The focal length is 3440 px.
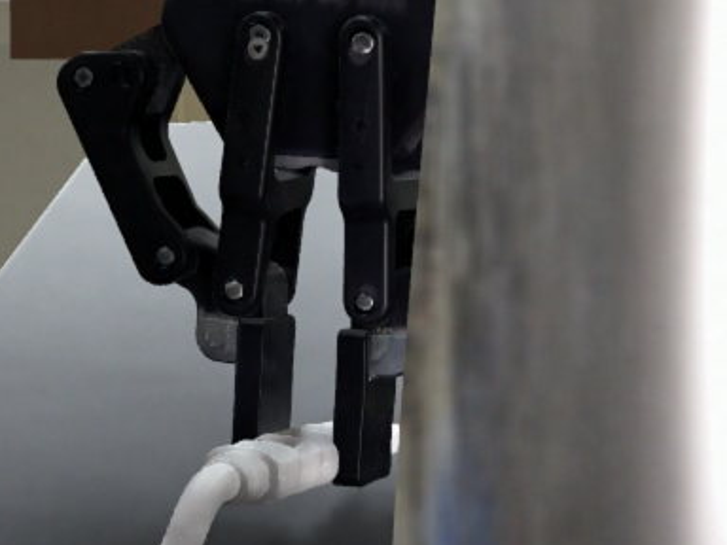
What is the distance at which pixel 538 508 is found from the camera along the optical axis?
0.501 metres

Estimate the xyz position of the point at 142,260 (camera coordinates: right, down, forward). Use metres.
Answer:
(-0.052, -0.003, 0.815)

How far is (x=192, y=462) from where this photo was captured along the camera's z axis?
2.910 feet

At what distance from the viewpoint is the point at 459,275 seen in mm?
509

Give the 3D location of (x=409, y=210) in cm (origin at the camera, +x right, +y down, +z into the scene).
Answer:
(1.1, -1.5, 81.4)

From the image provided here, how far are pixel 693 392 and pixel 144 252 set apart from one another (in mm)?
340

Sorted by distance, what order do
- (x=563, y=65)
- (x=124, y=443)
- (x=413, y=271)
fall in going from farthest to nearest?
(x=124, y=443) → (x=413, y=271) → (x=563, y=65)

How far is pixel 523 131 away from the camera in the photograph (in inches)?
19.53

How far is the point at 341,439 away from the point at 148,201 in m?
0.073

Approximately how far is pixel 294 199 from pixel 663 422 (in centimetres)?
33.3

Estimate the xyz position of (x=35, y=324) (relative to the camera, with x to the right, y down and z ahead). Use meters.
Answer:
(-0.099, 0.016, 1.033)

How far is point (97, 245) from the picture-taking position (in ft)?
3.756

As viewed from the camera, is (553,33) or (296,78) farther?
(296,78)

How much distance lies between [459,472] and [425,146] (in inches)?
1.99

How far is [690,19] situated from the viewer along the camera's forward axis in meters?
0.483

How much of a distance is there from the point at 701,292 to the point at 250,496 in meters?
0.292

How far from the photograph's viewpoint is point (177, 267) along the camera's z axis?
0.812 meters

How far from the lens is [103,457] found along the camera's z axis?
891mm

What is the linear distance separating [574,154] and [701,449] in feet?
0.151

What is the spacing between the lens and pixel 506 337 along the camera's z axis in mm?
501

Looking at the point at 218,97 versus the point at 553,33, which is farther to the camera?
the point at 218,97

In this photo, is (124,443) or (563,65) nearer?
(563,65)

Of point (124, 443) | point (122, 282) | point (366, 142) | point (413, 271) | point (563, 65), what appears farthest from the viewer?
point (122, 282)
